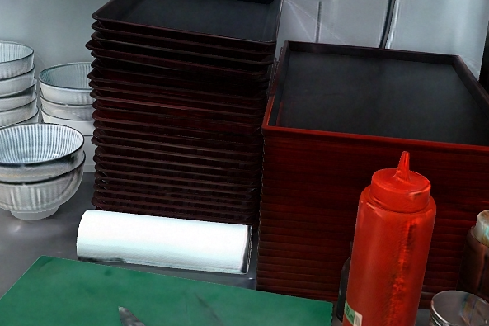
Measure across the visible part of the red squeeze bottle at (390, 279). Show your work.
Physical span: about 7.6 cm
Edges: (348, 273), (422, 285)
Span in the image = sqrt((422 - 348)^2 + (285 - 273)^2) = 75 px
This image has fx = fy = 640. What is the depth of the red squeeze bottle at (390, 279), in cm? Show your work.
Distance = focal length * physical span / span in the image = 640 * 7.6 / 75 = 64.9 cm
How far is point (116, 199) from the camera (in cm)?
88.8
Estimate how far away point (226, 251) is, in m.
0.816
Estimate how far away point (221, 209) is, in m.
0.891
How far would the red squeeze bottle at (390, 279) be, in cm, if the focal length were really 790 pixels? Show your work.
Distance = focal length * physical span / span in the image = 790 * 7.6 / 75 = 80.1 cm
